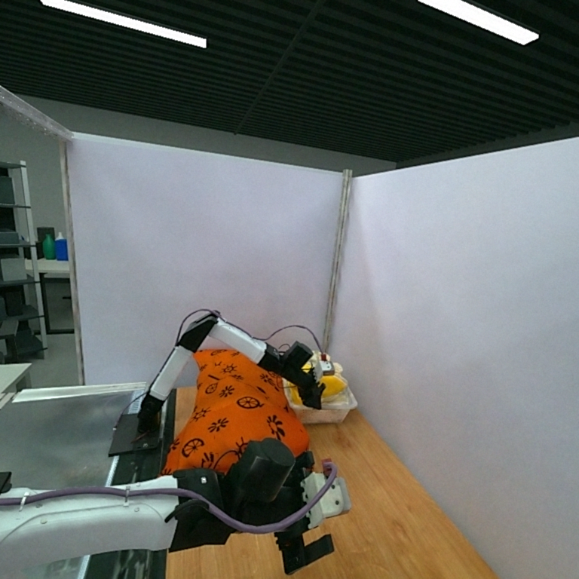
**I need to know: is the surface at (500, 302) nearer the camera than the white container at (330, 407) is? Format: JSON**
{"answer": true}

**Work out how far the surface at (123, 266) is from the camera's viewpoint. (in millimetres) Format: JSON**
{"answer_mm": 1112}

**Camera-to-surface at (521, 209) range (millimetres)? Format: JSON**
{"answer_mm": 626}

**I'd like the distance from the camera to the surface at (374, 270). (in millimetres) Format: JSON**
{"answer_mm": 1134}

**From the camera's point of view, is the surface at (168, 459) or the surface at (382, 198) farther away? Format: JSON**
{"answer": "surface at (382, 198)"}

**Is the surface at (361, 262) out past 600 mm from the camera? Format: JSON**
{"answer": true}

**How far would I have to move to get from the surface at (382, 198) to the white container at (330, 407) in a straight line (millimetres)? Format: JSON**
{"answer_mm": 787}

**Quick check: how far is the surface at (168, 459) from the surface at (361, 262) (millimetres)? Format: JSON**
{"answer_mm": 955}

